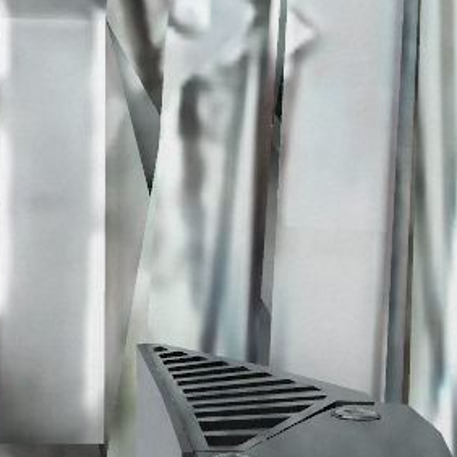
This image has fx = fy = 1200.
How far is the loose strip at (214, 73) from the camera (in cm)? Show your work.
Actual size ~ 1.9 cm
Edge pixels: (163, 70), (275, 77)
Size in the image = sqrt((275 - 163)**2 + (77 - 70)**2) = 112 px
Depth = focal length * actual size / size in the image = 1200 * 1.9 / 112 = 20.4 cm
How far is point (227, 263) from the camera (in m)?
0.201
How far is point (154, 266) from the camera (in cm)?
20.2
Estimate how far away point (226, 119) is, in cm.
20.1
